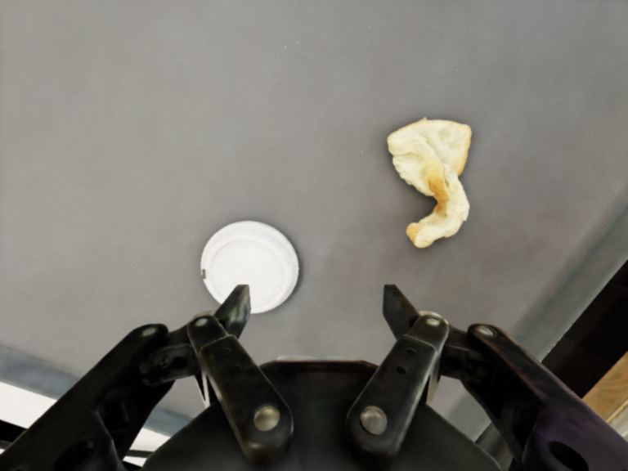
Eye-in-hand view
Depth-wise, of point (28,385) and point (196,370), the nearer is point (196,370).
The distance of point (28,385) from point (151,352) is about 11.1 in.
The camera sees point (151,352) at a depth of 3.2 in.
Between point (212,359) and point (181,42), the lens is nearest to point (212,359).
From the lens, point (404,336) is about 3.1 in away.
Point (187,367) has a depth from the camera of 3.6 in.
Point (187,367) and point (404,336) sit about 3.4 in from each other.
